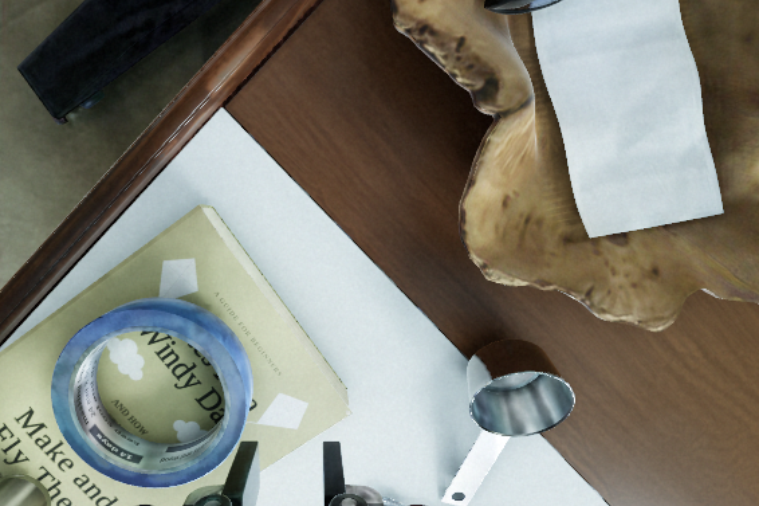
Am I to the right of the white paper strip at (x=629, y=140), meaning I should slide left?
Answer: nope
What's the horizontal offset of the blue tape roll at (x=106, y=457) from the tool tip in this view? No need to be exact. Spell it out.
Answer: nine centimetres left
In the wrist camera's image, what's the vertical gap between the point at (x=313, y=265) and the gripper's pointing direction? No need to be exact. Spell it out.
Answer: seven centimetres up
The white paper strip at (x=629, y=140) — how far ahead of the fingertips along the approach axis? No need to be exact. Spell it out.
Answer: seven centimetres
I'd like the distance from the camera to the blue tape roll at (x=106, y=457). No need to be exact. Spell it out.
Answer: twenty-one centimetres
